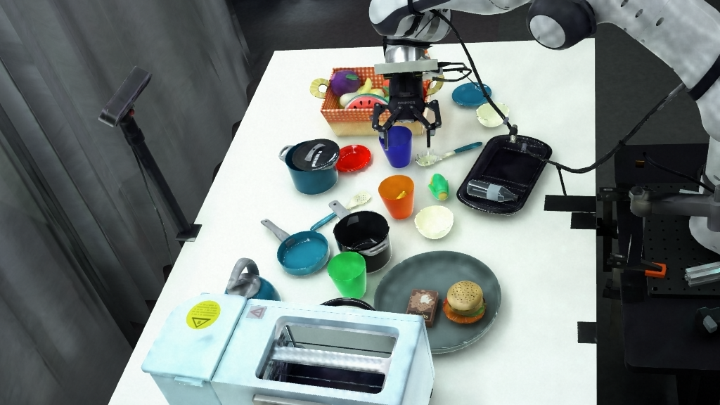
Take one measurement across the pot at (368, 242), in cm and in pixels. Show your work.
Actual size ≈ 13.5 cm
Edges: (358, 211), (367, 273)
Size in the image = √((367 − 358)² + (273 − 211)²) = 63 px
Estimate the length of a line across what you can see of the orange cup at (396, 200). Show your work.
Actual size ≈ 9.7 cm
Edges: (396, 175), (396, 219)
Size in the image = 219 − 175 = 44 px
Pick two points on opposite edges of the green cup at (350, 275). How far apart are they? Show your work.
Actual size ≈ 7.7 cm
Edges: (329, 275), (366, 275)
Size in the image = 366 − 329 = 37 px
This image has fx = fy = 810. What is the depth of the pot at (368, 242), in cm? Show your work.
Depth = focal length × actual size ÷ size in the image = 810 × 13.5 ÷ 63 = 173.6 cm
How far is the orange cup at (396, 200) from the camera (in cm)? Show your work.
Depth = focal length × actual size ÷ size in the image = 810 × 9.7 ÷ 44 = 178.6 cm
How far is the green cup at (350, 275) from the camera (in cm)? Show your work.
Depth = focal length × actual size ÷ size in the image = 810 × 7.7 ÷ 37 = 168.6 cm
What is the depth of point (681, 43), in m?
1.28
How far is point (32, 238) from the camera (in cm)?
207.8
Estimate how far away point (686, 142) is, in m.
2.94
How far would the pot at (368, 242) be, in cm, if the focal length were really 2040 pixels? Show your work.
Depth = focal length × actual size ÷ size in the image = 2040 × 13.5 ÷ 63 = 437.1 cm
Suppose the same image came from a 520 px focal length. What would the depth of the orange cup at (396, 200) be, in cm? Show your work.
Depth = focal length × actual size ÷ size in the image = 520 × 9.7 ÷ 44 = 114.6 cm
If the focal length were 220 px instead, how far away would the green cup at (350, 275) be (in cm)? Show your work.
Depth = focal length × actual size ÷ size in the image = 220 × 7.7 ÷ 37 = 45.8 cm
